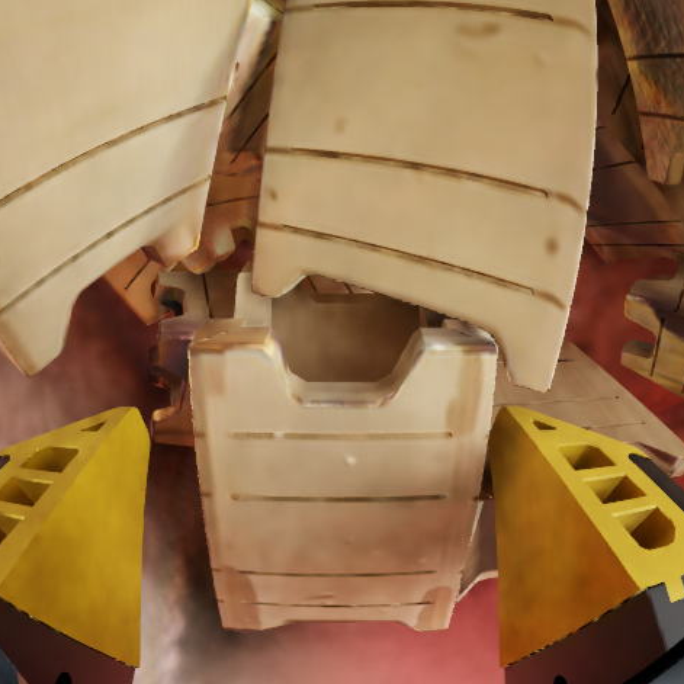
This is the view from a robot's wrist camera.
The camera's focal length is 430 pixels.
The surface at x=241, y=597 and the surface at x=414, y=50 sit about 153 mm from each other.
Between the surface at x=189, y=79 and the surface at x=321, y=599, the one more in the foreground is the surface at x=189, y=79.
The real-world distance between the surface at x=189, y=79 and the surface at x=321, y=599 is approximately 140 mm.
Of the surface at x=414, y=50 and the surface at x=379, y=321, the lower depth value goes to the surface at x=414, y=50.
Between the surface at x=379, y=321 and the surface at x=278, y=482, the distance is 59 mm.
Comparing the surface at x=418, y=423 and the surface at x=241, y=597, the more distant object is the surface at x=241, y=597.
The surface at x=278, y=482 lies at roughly 93 mm from the camera.
